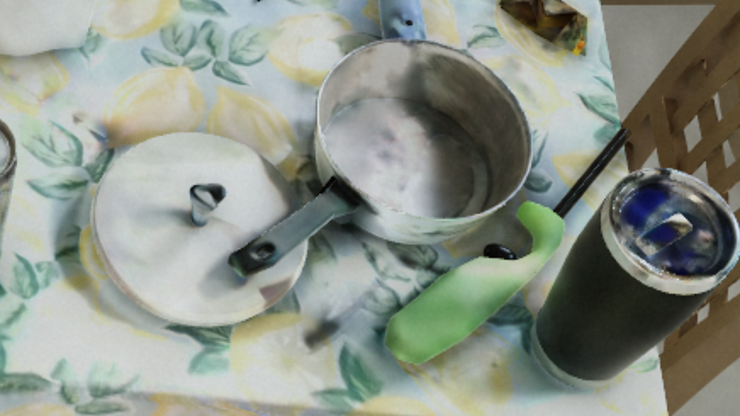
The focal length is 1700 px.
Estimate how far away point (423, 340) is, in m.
1.16
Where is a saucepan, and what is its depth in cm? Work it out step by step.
Position in the image: (428, 111)
Edge pixels: (353, 49), (387, 239)
Size in pixels = √((387 - 353)² + (239 - 49)²) = 193 px
True size ≈ 14.4 cm
Depth = focal length · true size / size in pixels = 1700 · 14.4 / 193 = 126.8 cm
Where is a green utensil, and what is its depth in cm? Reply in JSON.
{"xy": [464, 287], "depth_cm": 118.8}
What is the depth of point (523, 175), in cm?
120.4
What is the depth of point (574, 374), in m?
1.17
